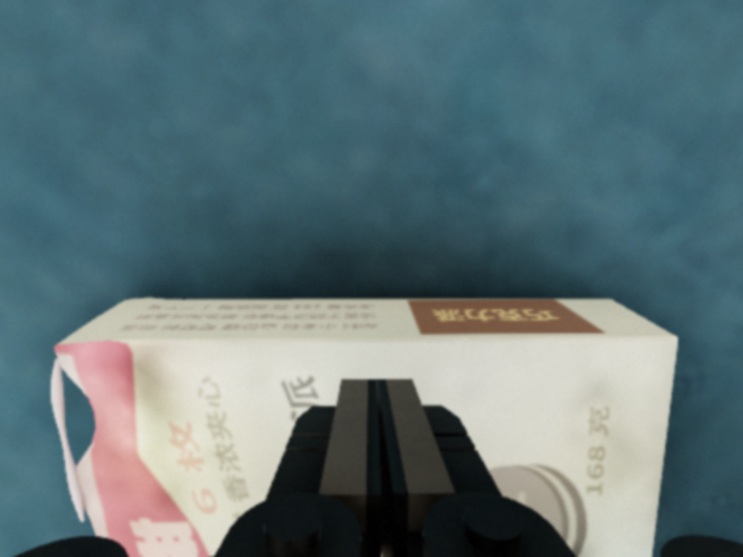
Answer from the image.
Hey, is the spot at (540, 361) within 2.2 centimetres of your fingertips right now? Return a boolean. false
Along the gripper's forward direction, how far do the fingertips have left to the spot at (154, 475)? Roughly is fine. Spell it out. three centimetres
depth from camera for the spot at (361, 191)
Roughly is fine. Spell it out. thirteen centimetres
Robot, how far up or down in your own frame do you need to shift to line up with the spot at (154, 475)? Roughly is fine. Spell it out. down: three centimetres
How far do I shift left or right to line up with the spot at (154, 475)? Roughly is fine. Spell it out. left: six centimetres
